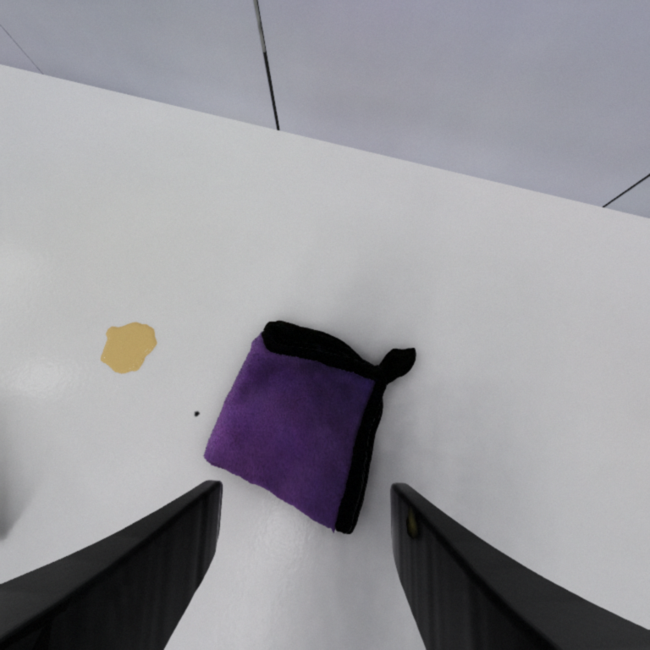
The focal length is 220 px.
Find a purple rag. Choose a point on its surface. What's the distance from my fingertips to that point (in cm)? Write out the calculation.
Where the fingertips would meet: pixel (308, 506), depth ≈ 7.9 cm
Purple rag: pixel (311, 394), depth ≈ 15.6 cm
Forward = object depth − fingertip depth = 15.6 − 7.9 = 7.7 cm
Right of the fingertips ≈ -0.3 cm
Down from the fingertips ≈ -1.6 cm
Straight-line distance = √(forward² + right² + down²) = √(7.7² + (-0.3)² + (-1.6)²) = 7.9 cm
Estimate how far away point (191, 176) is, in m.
0.251
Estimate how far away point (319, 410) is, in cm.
15.2
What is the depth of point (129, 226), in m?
0.228
